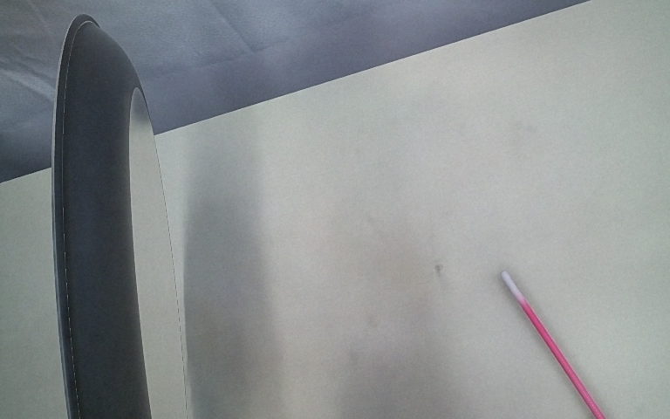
<question>What's the length of the vector from the pink thin stick seen at (583, 394) to the point at (449, 191)?</question>
<answer>roughly 15.8 centimeters</answer>
<question>depth of the pink thin stick seen at (583, 394)</question>
<answer>About 36.2 centimeters from the camera.</answer>
<question>Could you estimate how far the point at (470, 67) is from the camera?</question>
<answer>About 47.0 centimeters from the camera.</answer>
<question>Depth estimate for the point at (609, 78), please.</question>
<answer>It's 43.0 centimeters away.</answer>
<question>So how far away from us is the point at (318, 272) in this picture?</question>
<answer>The depth is 45.1 centimeters.</answer>
<question>Let me know the depth of the point at (101, 172).</question>
<answer>Looks like 18.2 centimeters.</answer>
<question>How far into the scene is the point at (351, 300), counting from the camera?</question>
<answer>Somewhere near 43.5 centimeters.</answer>
